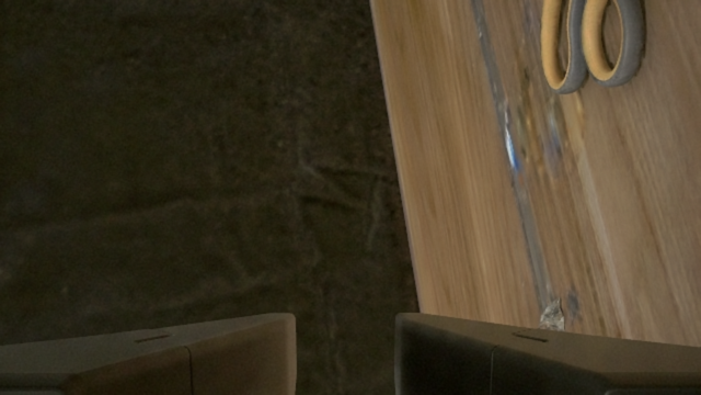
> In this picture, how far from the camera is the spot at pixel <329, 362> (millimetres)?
717 mm.
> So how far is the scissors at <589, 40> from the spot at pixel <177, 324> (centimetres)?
46.5 cm.
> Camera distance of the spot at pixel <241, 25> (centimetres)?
85.3 cm.
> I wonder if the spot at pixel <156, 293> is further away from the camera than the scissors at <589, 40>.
Yes.
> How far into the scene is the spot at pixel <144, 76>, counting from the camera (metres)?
0.805 m.
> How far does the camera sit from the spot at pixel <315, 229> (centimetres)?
76.9 cm.
